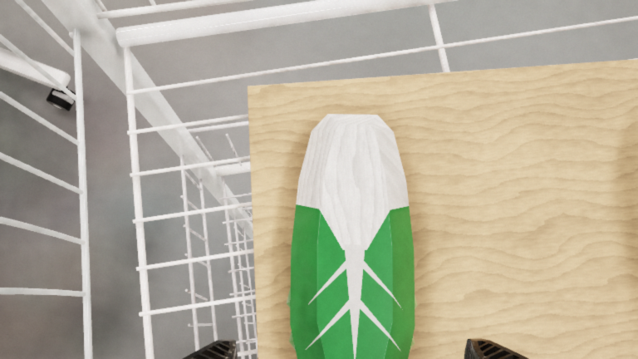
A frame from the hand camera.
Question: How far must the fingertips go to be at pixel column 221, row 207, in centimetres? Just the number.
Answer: 9.5

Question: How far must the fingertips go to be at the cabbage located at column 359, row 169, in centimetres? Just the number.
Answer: 6.5

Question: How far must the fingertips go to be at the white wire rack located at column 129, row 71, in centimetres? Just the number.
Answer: 17.9

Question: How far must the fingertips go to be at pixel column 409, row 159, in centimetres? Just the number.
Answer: 9.1

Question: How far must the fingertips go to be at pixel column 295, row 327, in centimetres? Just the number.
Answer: 2.5

